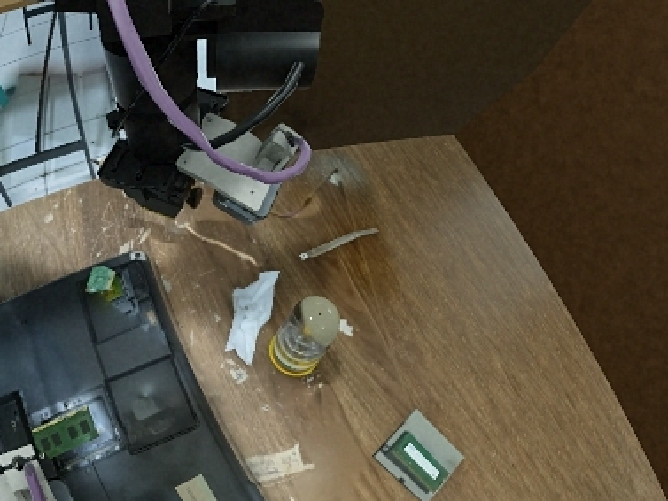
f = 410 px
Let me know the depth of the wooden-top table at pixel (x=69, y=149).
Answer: 1112 millimetres
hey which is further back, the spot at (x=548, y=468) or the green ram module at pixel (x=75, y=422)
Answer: the spot at (x=548, y=468)
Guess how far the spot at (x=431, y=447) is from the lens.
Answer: 402 millimetres
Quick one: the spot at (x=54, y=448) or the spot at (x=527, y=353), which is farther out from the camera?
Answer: the spot at (x=527, y=353)
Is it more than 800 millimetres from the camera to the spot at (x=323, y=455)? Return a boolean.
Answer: false
